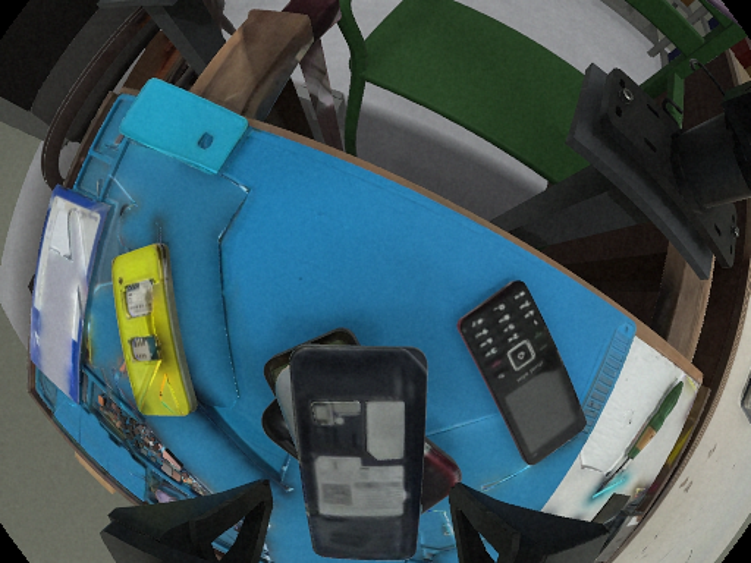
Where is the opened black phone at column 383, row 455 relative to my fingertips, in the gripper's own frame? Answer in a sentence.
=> In gripper coordinates, the offset from the fingertips to the opened black phone at column 383, row 455 is 1.1 cm right, 1.7 cm up and 1.2 cm forward.
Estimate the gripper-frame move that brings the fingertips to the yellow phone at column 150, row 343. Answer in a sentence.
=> Using the gripper's own axes, the move from the fingertips to the yellow phone at column 150, row 343 is 15.0 cm left, 5.4 cm up and 5.6 cm forward.
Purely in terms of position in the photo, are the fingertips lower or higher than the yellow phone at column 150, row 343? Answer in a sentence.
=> The fingertips are lower in the photo.
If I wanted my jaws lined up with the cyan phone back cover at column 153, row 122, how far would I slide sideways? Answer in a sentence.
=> The lateral shift required before the jaws line up with the cyan phone back cover at column 153, row 122 is 16.8 cm left.
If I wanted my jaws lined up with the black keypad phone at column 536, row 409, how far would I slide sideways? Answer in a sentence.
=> The lateral shift required before the jaws line up with the black keypad phone at column 536, row 409 is 11.3 cm right.
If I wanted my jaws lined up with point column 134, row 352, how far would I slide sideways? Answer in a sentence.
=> The lateral shift required before the jaws line up with point column 134, row 352 is 16.9 cm left.
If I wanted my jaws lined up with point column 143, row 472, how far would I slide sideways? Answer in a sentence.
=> The lateral shift required before the jaws line up with point column 143, row 472 is 19.2 cm left.
